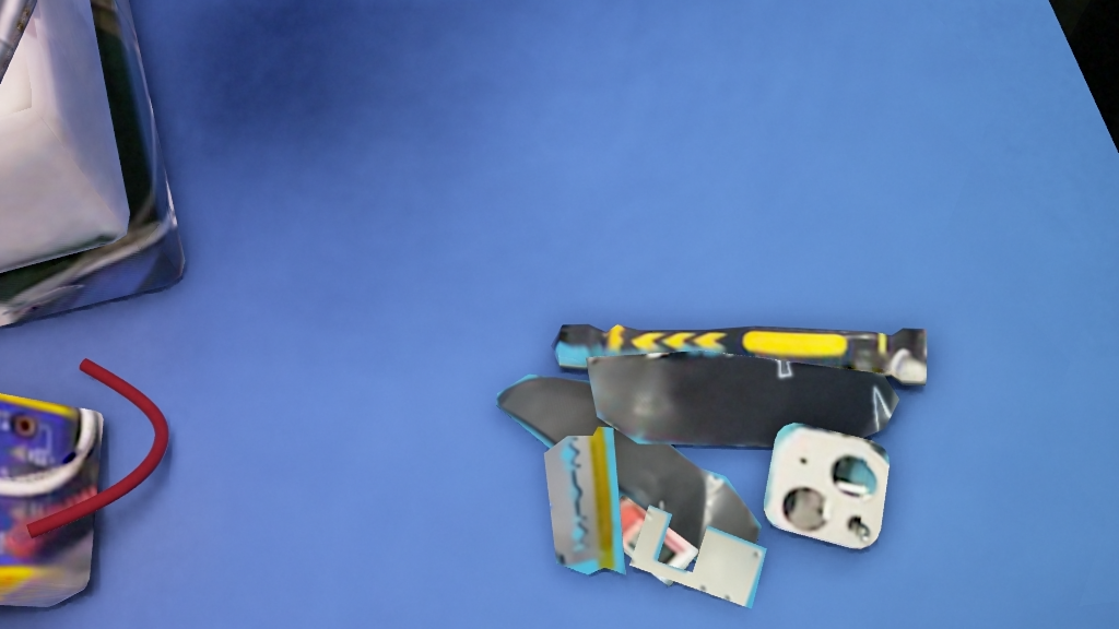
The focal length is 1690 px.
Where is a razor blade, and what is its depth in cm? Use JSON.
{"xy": [581, 491], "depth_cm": 53.3}
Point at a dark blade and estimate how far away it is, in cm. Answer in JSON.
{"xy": [706, 391], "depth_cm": 53.6}
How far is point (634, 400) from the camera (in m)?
0.538
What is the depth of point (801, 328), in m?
0.541
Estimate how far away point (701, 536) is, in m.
0.526
